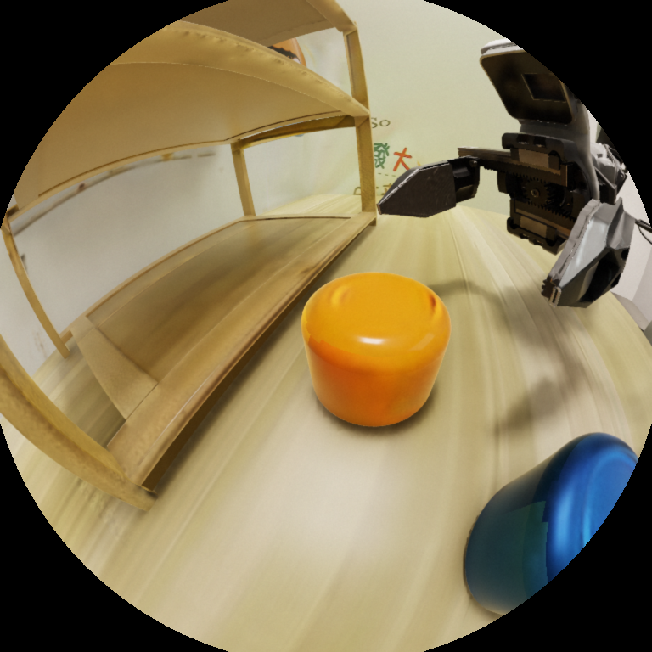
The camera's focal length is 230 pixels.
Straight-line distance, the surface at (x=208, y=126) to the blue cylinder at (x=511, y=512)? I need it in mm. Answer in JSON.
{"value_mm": 318}
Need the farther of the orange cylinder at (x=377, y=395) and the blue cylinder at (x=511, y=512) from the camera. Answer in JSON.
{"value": "orange cylinder"}
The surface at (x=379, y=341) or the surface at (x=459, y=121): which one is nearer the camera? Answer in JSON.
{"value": "surface at (x=379, y=341)"}
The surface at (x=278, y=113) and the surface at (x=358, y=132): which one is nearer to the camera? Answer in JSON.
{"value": "surface at (x=278, y=113)"}
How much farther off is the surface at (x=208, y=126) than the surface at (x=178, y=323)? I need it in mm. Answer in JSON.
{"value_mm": 39}
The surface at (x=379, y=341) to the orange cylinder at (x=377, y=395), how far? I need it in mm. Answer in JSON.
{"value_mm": 17}
